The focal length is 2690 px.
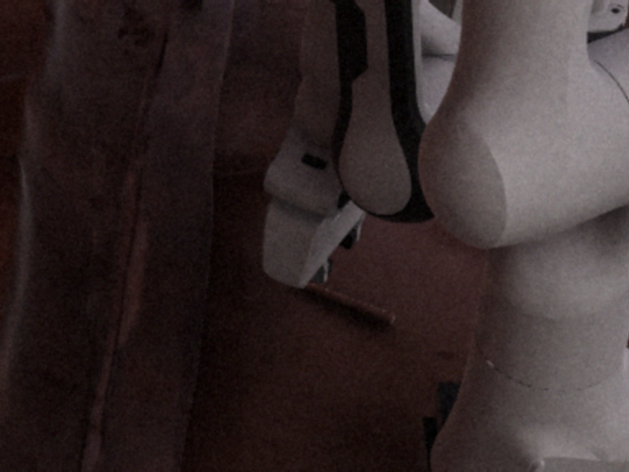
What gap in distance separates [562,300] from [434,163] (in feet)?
0.540

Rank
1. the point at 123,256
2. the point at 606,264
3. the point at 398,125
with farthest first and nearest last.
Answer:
the point at 123,256
the point at 398,125
the point at 606,264

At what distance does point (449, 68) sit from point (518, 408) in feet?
0.965

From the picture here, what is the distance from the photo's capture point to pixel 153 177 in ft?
7.876

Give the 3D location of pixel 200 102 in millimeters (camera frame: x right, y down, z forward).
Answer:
(-105, -123, 2482)

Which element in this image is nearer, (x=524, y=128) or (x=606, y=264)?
(x=524, y=128)

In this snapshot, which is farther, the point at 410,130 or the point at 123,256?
the point at 123,256

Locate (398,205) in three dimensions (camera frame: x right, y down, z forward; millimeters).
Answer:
(63, -23, 2020)

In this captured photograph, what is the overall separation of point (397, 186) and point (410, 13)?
0.135 m

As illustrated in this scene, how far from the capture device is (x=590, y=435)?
1.924 m

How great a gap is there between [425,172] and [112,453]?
50.6 centimetres

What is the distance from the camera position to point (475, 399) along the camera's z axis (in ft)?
6.364

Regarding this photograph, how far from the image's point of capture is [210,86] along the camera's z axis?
250.2cm

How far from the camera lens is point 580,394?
1899 millimetres

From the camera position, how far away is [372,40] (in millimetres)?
1970

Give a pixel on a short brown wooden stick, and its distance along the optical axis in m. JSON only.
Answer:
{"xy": [384, 315], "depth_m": 2.306}

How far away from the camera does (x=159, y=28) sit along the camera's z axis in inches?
100.90

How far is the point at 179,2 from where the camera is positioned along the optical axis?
2.589 metres
